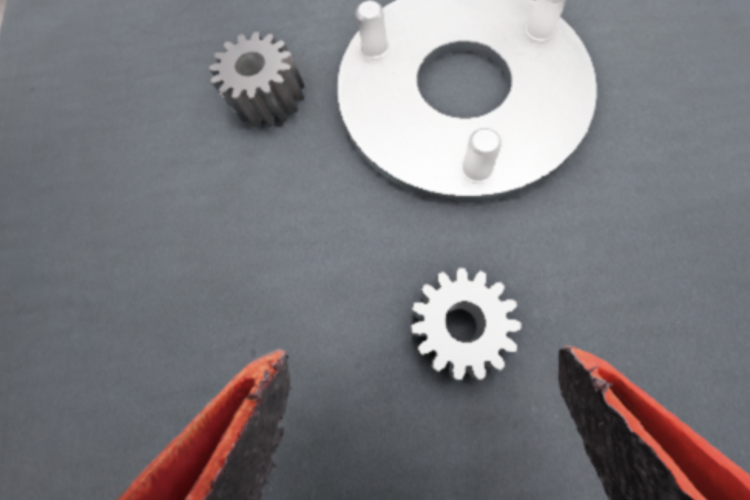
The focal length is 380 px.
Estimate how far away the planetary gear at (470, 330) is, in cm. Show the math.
Actual size ≈ 4.1 cm
Edges: (436, 286), (501, 370)
Apparent size = √((501 - 436)² + (370 - 286)²) = 106 px
Depth = focal length × actual size / apparent size = 380 × 4.1 / 106 = 14.7 cm
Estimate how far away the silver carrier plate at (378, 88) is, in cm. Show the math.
Actual size ≈ 13.6 cm
Edges: (338, 94), (597, 90)
Apparent size = √((597 - 338)² + (94 - 90)²) = 259 px
Depth = focal length × actual size / apparent size = 380 × 13.6 / 259 = 20.0 cm
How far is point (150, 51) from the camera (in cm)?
23.5
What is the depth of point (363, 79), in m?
0.209
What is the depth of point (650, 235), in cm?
18.0
